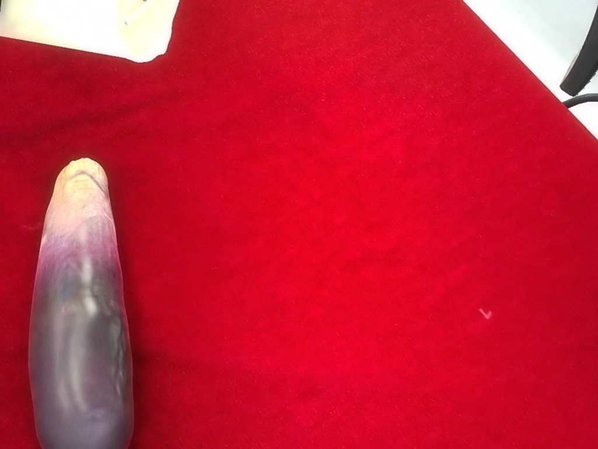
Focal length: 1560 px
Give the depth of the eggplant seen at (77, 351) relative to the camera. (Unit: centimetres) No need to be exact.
66 cm.
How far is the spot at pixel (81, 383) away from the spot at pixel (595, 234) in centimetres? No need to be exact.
27 cm.
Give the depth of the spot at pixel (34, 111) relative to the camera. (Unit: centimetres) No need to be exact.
77 cm.
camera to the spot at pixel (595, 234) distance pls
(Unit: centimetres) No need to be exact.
77 cm.
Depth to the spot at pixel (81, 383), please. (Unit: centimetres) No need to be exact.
65 cm.
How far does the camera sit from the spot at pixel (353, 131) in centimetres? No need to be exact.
78 cm.
